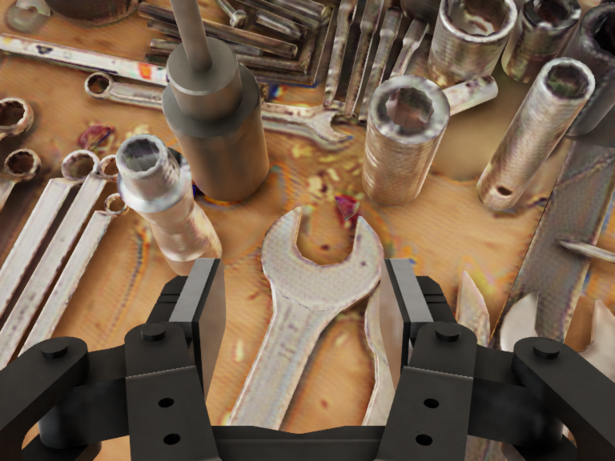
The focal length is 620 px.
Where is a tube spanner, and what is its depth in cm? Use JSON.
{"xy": [518, 142], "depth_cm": 23.6}
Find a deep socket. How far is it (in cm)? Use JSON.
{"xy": [394, 130], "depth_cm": 23.1}
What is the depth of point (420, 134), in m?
0.23
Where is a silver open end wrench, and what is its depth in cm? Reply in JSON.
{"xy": [289, 346], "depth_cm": 25.8}
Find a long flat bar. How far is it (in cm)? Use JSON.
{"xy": [133, 69], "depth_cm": 30.8}
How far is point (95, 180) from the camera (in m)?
0.28
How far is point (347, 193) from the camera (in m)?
0.29
